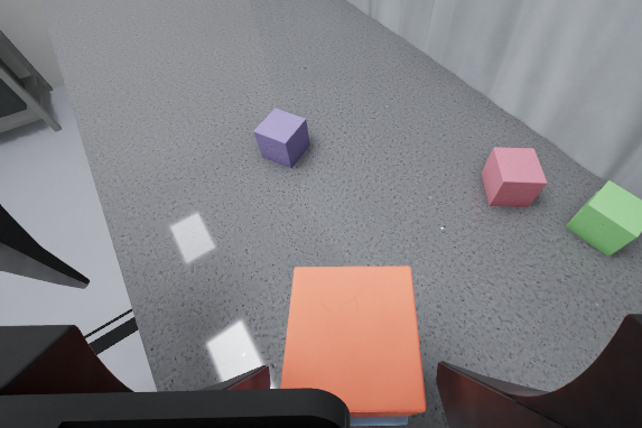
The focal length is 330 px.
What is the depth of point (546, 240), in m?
0.401
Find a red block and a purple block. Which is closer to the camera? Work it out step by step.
Red block: pixel (509, 171), depth: about 39.6 cm
Purple block: pixel (281, 147), depth: about 43.7 cm
Compare the depths: 39.6 < 43.7
Closer: red block
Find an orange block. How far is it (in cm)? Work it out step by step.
Pixel: (379, 373)
Edges: (285, 342), (418, 341)
Size in pixels = sqrt((418 - 285)^2 + (342 - 341)^2) = 133 px
Real size: about 5.4 cm
Distance = focal length * real size / size in pixels = 330 * 5.4 / 133 = 13.4 cm
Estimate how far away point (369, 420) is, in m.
0.160
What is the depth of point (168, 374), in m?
0.313
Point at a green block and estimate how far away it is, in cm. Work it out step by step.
Pixel: (602, 229)
Edges: (592, 245), (629, 192)
Size in pixels = sqrt((629 - 592)^2 + (245 - 192)^2) = 65 px
Real size: about 7.3 cm
Distance = focal length * real size / size in pixels = 330 * 7.3 / 65 = 37.1 cm
